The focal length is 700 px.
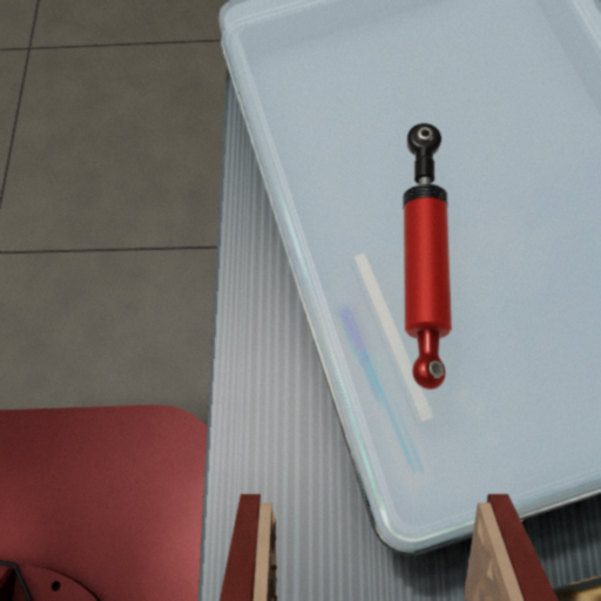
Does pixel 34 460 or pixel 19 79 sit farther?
pixel 19 79

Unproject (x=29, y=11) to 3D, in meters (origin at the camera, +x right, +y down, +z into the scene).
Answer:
(-0.490, -0.524, 1.276)

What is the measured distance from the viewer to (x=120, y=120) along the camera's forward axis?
1171mm

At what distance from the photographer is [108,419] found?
74.1 cm

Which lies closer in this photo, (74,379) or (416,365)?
(416,365)

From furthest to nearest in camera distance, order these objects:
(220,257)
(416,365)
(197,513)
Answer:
(197,513)
(220,257)
(416,365)

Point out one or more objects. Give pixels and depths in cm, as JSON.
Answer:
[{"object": "red shock absorber", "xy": [434, 283], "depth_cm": 16.8}]

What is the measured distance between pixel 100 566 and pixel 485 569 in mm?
650

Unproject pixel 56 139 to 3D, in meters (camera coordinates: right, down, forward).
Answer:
(-0.403, -0.267, 1.165)

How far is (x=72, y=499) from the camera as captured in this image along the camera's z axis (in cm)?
71.3

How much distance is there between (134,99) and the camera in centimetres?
118.6

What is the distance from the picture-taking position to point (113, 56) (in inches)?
48.17

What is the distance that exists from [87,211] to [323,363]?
3.271ft

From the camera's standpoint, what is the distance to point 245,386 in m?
0.219

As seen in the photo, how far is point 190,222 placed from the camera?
1090 millimetres

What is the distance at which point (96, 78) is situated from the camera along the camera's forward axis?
1208 mm

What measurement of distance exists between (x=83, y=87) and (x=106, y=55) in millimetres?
73

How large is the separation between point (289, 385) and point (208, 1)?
119.1cm
